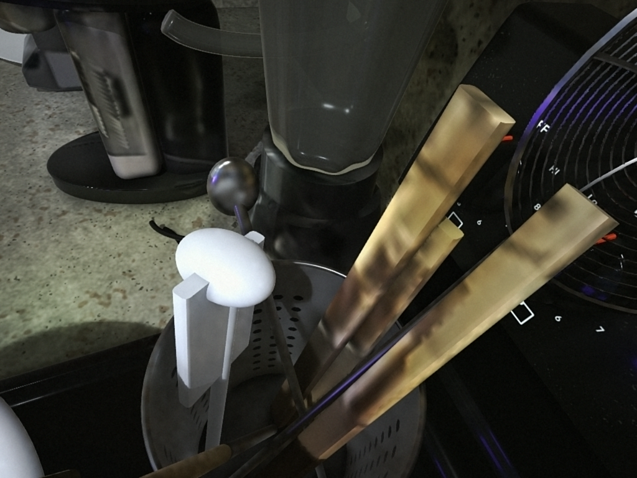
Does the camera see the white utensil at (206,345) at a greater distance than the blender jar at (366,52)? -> nope
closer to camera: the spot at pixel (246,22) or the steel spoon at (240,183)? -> the steel spoon at (240,183)
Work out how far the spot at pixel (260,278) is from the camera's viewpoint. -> about 5.9 inches
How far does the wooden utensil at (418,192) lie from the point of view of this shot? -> about 5.2 inches
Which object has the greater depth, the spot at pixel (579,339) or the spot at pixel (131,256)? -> the spot at pixel (131,256)
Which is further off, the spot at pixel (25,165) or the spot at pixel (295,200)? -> the spot at pixel (25,165)
